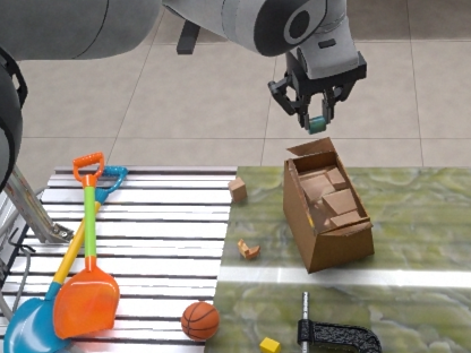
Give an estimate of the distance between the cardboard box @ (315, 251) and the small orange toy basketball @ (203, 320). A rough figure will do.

approx. 0.21 m

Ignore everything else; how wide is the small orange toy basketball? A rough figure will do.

approx. 0.06 m

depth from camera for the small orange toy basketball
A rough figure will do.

approx. 0.92 m

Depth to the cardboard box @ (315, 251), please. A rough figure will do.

approx. 0.96 m

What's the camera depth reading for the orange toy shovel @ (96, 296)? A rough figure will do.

approx. 0.97 m

